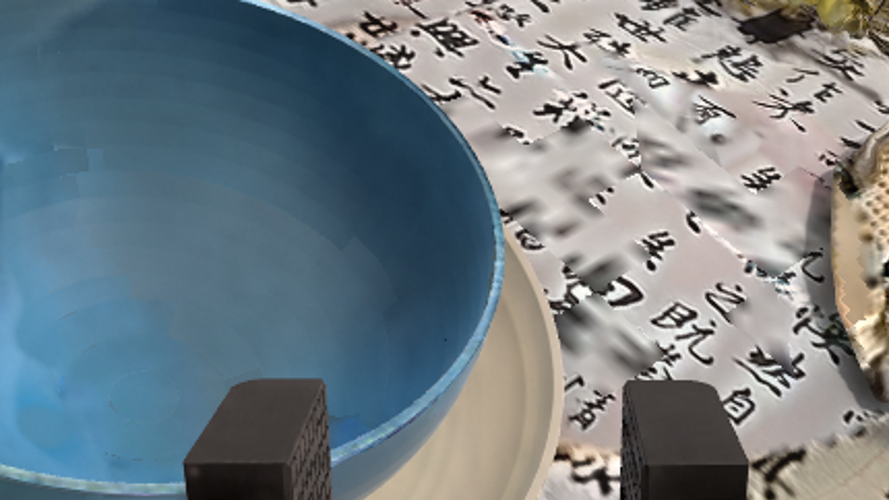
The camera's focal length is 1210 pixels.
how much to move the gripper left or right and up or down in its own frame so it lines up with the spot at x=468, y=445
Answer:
The sideways and vertical offset from the gripper's axis to the spot at x=468, y=445 is 1.0 centimetres to the left and 8.1 centimetres down.
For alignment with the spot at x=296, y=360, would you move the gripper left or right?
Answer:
Left.
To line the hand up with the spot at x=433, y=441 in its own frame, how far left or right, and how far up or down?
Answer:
Move 1.9 centimetres to the left and 8.0 centimetres down.
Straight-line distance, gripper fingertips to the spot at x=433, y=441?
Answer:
Estimated at 21.3 centimetres.
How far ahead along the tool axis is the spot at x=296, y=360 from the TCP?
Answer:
Close to 19.8 centimetres.
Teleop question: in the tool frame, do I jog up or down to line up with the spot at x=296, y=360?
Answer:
In gripper coordinates, pointing straight at the spot at x=296, y=360 requires the gripper to move down.
